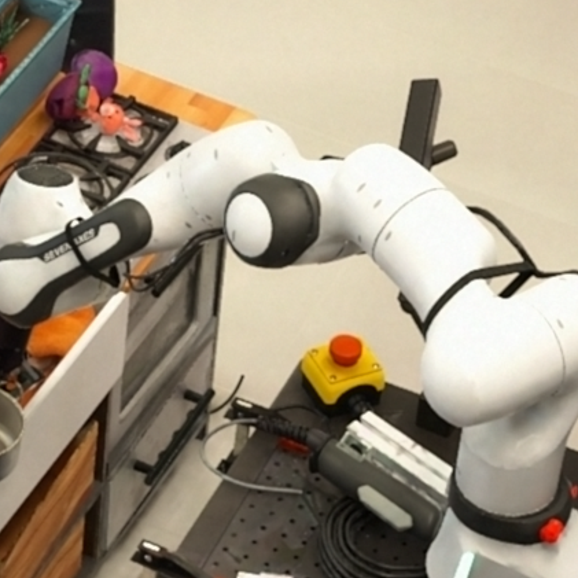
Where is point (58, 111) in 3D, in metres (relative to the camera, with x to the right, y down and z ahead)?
(-0.302, -0.232, 4.753)

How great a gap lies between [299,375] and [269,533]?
280 mm

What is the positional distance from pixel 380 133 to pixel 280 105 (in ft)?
0.55

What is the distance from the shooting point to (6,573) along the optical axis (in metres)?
4.58

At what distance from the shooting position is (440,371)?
371.9 centimetres

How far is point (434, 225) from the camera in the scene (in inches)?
150.45

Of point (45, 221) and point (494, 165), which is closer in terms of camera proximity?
point (45, 221)

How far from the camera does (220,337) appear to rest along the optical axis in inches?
211.98

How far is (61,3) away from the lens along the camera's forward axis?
475.0 cm

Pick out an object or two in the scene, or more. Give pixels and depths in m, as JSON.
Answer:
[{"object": "dark purple plush toy", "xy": [58, 105], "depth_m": 4.749}, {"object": "stop button", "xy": [335, 367], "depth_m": 4.250}]

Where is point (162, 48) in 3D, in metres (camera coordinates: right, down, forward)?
(-0.204, -0.389, 5.876)

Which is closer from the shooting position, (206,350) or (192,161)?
(192,161)

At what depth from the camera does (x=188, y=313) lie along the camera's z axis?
16.350ft

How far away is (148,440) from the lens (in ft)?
16.25

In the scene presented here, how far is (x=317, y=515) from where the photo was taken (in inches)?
162.61

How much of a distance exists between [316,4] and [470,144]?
41.3cm

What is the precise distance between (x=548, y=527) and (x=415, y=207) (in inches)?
14.66

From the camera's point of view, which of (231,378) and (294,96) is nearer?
(231,378)
